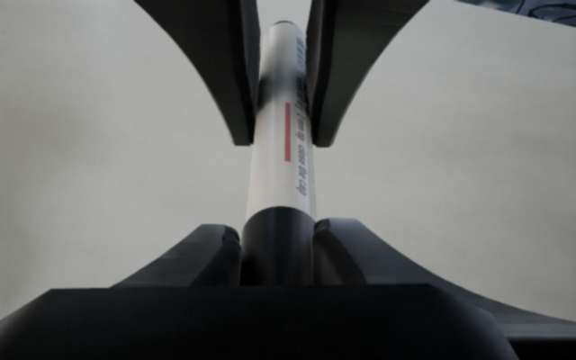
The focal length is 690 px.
Find the depth of the spot at 517,211. Answer in meters. Digits only.
Answer:
0.315
Tell me how far it is between the spot at 301,40 and the spot at 135,110. Answer in meters. Digits only.
Answer:
0.222
Tell me if the spot at 135,110 is beyond 0.7 m from the camera. (yes/no)
Answer:
no
Give me the range from the camera to the spot at 388,37. Answer in meters. Digits only.
Answer:
0.133
What's the 3D distance the spot at 388,37 to the spot at 74,138? Answer in meters. Digits only.
Answer:
0.273
For the spot at 422,0 and the spot at 74,138, whose distance to the camera is larger?
Answer:
spot at 74,138
